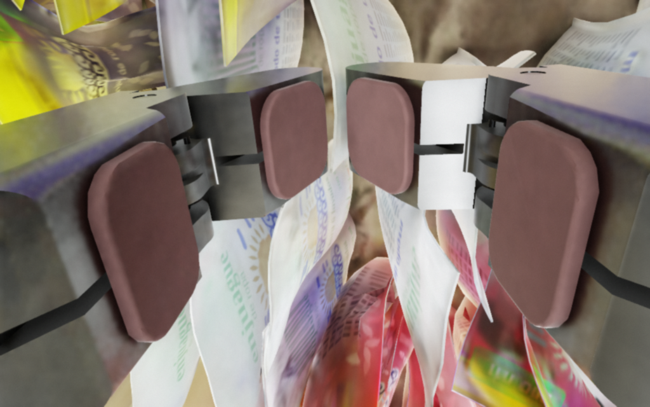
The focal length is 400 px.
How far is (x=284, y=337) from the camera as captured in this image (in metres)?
0.24

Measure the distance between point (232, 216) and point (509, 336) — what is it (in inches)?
5.95

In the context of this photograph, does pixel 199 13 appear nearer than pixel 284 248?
Yes

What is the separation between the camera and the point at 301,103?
110 mm

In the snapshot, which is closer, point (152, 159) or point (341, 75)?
point (152, 159)

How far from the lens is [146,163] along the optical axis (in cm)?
6.0

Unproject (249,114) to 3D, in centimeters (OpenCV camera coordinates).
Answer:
(-1.8, -2.1, 9.6)

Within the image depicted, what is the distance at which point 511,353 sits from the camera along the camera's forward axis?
0.18 m

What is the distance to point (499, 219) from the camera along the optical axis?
70mm

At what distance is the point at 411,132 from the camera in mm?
98

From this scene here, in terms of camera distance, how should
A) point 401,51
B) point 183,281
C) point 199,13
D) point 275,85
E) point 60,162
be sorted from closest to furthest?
point 60,162, point 183,281, point 275,85, point 199,13, point 401,51

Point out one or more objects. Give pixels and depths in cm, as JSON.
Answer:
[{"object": "white sachet", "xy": [405, 248], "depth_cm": 20.2}]

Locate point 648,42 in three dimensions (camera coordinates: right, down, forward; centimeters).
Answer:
(13.4, -6.7, 16.6)

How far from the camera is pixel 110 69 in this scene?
23.2cm

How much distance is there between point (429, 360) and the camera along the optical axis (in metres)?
0.16

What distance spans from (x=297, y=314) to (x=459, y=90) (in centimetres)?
19.3

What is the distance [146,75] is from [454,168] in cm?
23.9

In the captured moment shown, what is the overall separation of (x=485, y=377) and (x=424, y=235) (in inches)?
2.62
